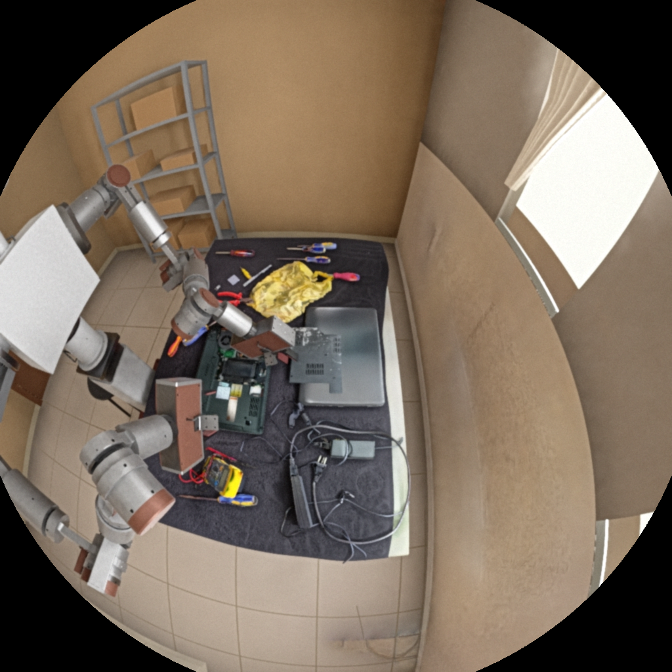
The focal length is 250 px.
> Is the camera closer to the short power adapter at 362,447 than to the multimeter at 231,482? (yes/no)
No
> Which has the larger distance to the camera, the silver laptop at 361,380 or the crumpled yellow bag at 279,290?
It would be the crumpled yellow bag.
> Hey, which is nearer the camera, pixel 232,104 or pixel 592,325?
Pixel 592,325, by the look of it.
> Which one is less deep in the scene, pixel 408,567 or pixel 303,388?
Pixel 303,388, by the look of it.
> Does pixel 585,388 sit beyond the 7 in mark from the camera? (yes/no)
Yes
